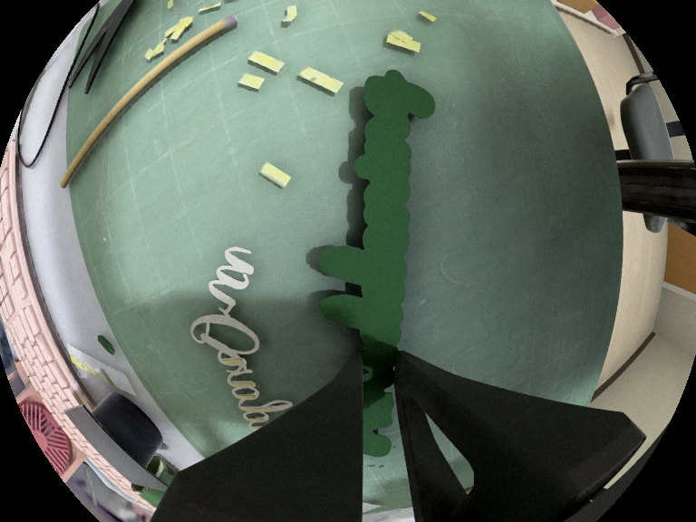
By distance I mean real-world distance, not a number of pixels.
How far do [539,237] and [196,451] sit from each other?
237 mm

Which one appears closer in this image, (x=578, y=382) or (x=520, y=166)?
(x=520, y=166)

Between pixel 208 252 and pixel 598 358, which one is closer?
pixel 208 252

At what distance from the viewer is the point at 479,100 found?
70 mm

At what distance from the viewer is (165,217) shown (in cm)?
7.8

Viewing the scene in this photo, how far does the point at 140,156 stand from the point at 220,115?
0.041m

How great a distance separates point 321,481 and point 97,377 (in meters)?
0.212

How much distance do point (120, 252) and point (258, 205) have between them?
0.076 metres

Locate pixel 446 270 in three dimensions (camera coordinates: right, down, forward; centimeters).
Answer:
(3.5, 0.3, 8.5)

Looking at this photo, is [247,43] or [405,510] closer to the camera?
[247,43]

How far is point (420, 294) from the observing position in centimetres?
8.6

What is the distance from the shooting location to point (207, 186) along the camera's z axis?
0.249 ft

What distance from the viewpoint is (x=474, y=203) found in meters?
0.079

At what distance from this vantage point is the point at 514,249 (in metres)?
0.083

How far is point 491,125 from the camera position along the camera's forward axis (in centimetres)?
7.2

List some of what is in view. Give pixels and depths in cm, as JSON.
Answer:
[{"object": "thin wooden stick", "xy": [115, 111], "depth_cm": 6.0}, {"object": "torn paper scrap", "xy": [83, 358], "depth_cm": 9.5}, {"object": "green lettering cutout", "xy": [376, 320], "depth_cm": 7.9}, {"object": "white script cutout", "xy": [251, 386], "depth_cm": 9.2}, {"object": "small black graduation cap", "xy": [117, 414], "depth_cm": 8.7}]

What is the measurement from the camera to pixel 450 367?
9.5cm

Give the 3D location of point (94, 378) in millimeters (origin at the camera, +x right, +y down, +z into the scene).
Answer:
(-193, 89, 102)
